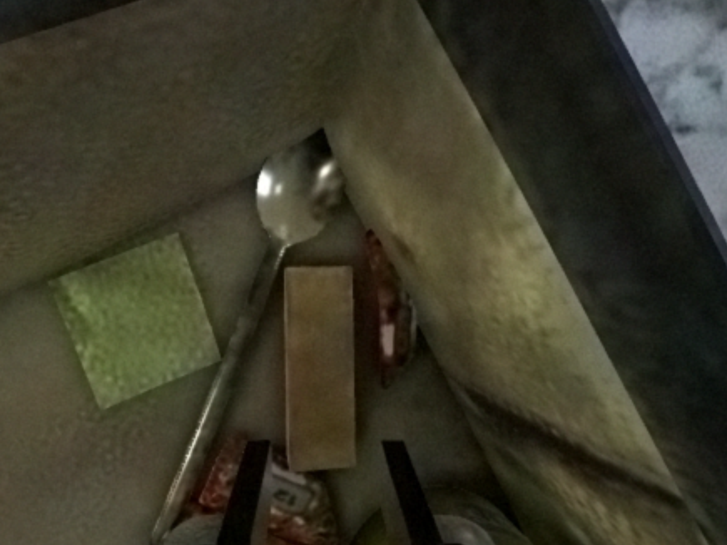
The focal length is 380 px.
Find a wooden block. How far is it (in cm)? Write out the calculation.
Pixel: (311, 435)
Endpoints: (318, 267), (321, 469)
Size in pixels = sqrt((321 - 318)**2 + (469 - 267)**2) = 202 px
Physical size ~ 7.3 cm
Depth = focal length * physical size / size in pixels = 380 * 7.3 / 202 = 13.7 cm
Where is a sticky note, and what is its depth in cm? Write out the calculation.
Pixel: (157, 336)
Endpoints: (112, 257), (163, 384)
Size in pixels = sqrt((163 - 112)**2 + (384 - 257)**2) = 137 px
Physical size ~ 5.1 cm
Depth = focal length * physical size / size in pixels = 380 * 5.1 / 137 = 14.1 cm
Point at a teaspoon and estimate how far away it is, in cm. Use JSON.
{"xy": [291, 183], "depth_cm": 15.1}
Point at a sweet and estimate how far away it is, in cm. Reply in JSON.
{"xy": [396, 340], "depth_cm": 15.1}
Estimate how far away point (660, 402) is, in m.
0.064
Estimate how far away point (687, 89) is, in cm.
18.5
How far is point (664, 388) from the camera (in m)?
0.062
